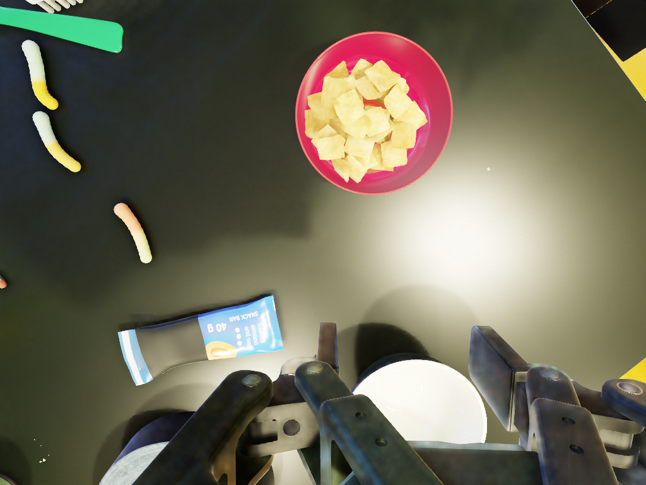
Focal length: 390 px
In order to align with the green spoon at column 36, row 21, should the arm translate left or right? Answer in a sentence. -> I'd say left.
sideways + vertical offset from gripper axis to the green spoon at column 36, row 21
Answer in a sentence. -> To center the green spoon at column 36, row 21 on the tool axis, the gripper moves 26.9 cm left and 18.7 cm up.
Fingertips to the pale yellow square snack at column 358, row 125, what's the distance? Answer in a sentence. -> The pale yellow square snack at column 358, row 125 is 19.4 cm away.
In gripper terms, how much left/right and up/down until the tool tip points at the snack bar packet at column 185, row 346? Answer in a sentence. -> Slide 16.1 cm left and 8.6 cm down.
